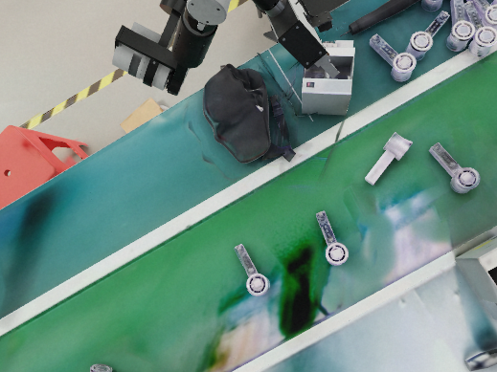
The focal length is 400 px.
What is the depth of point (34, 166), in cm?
149.0
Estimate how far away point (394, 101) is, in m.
1.117
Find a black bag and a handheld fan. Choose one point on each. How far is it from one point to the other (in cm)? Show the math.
Black bag: at (231, 123), depth ≈ 110.7 cm
Handheld fan: at (395, 147), depth ≈ 106.4 cm
Gap in the image plane ≈ 44.2 cm
Depth gap = 110.7 - 106.4 = 4.3 cm
Straight-line distance = √(gap in the image plane² + depth gap²) = √(44.2² + 4.3²) = 44.4 cm
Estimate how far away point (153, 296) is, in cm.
115.5
